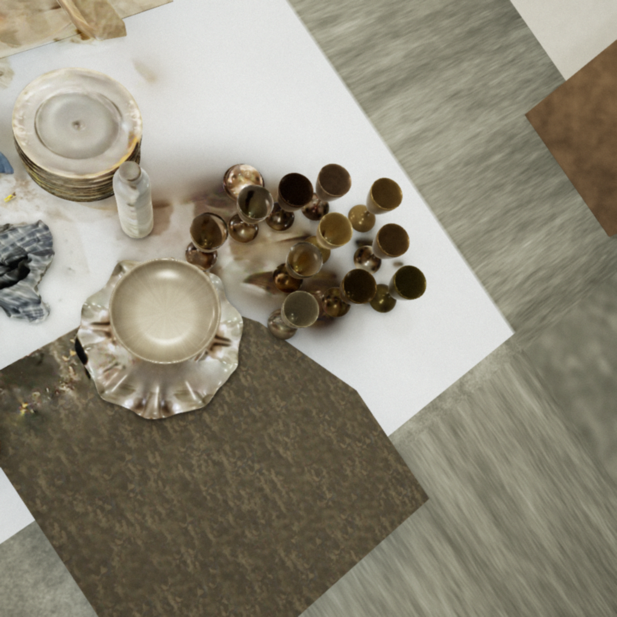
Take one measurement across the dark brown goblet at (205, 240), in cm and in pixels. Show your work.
True span ≈ 7.5 cm
Edges: (189, 233), (219, 247)
Span in the image = √((219 - 189)² + (247 - 233)²) = 33 px
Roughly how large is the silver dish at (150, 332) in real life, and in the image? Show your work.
True span ≈ 39.7 cm
Edges: (83, 303), (234, 370)
Span in the image = √((234 - 83)² + (370 - 303)²) = 165 px
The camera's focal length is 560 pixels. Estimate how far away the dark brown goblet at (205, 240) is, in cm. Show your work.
Depth = focal length × true span / span in the image = 560 × 7.5 / 33 = 127.3 cm
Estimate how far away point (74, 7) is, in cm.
136.6
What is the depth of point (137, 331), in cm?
111.4
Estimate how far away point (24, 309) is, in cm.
132.2
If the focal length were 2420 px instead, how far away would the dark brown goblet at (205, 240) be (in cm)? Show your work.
Depth = focal length × true span / span in the image = 2420 × 7.5 / 33 = 550.0 cm
